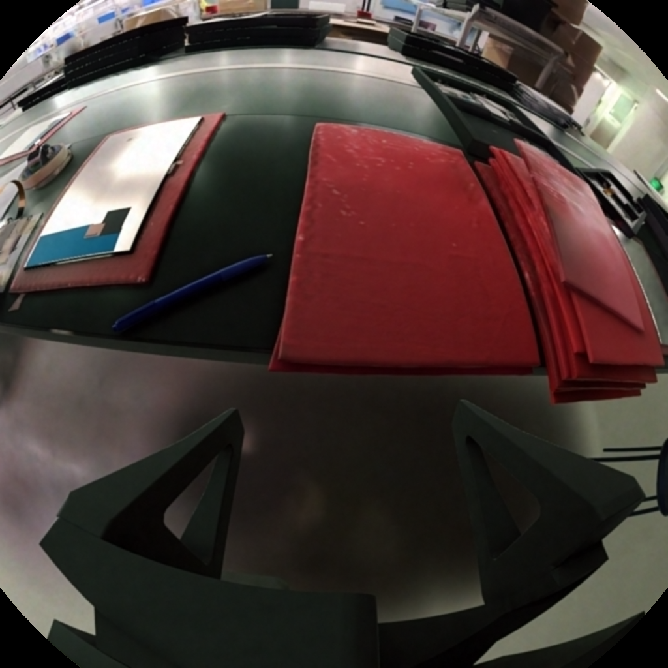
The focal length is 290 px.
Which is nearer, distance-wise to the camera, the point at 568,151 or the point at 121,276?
the point at 121,276

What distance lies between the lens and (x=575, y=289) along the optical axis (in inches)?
7.37

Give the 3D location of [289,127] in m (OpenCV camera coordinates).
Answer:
(-0.055, -0.257, 0.293)

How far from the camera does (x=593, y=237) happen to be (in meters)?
0.227

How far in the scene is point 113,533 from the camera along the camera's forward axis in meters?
0.036

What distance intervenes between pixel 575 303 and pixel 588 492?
0.732 feet

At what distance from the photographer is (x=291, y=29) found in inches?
20.00

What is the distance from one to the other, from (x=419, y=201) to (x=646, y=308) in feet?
1.106

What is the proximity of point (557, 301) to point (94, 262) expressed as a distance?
1.316 feet

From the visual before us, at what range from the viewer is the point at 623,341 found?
0.588ft

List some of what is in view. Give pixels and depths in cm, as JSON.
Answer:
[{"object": "rectangular panel", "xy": [77, 233], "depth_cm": 18.9}, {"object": "red bag", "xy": [377, 214], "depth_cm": 22.4}, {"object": "white tape roll", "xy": [57, 160], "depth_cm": 21.8}]

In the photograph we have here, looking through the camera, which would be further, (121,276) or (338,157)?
(338,157)

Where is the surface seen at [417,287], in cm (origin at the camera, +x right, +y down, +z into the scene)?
(5.9, -3.3, 19.9)

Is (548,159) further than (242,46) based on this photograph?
No

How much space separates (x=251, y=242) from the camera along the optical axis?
0.692 ft

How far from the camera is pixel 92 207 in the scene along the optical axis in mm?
204

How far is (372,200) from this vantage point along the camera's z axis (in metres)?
0.231

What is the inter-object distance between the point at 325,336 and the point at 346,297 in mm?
31
